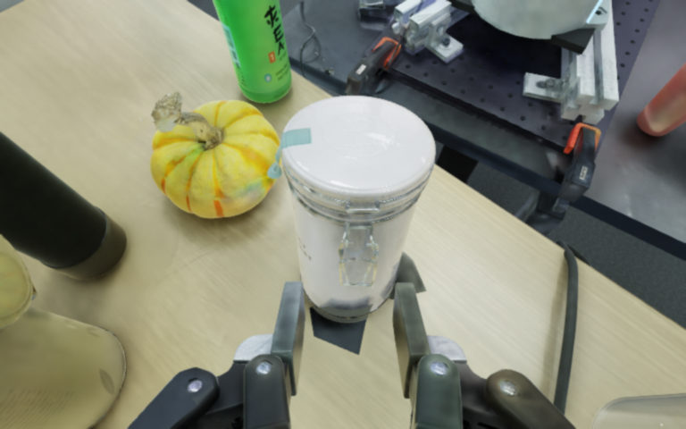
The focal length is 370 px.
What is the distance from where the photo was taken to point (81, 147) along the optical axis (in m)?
0.434

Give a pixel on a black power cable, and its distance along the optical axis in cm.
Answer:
(562, 400), 29.5 cm

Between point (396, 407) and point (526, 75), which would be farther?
point (526, 75)

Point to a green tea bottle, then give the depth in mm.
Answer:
(250,62), 406 mm

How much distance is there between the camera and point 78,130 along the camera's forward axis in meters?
0.446

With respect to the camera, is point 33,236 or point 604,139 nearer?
point 33,236

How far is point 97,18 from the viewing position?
1.770 ft

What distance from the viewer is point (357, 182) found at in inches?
7.76

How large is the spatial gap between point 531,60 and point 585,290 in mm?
297

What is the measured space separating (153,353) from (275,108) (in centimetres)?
29.9

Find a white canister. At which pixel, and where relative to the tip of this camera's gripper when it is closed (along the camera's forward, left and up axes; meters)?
[355, 238], offset (0.075, -0.005, 0.021)

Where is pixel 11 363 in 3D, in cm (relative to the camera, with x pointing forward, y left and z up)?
(21.2, 18.9, -8.5)

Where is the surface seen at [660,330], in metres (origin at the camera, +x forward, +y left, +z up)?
(0.341, -0.292, -0.106)

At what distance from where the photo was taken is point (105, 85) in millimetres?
480

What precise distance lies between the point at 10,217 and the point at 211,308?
0.543 feet

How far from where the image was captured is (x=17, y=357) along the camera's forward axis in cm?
21.6

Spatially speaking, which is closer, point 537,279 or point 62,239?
point 62,239

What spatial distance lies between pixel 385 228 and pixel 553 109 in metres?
0.338

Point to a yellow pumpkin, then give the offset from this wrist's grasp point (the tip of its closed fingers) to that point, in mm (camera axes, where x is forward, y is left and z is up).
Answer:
(229, 168), offset (186, 107, 77)

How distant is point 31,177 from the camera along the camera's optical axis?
0.862 feet

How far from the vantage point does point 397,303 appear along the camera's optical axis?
0.469ft
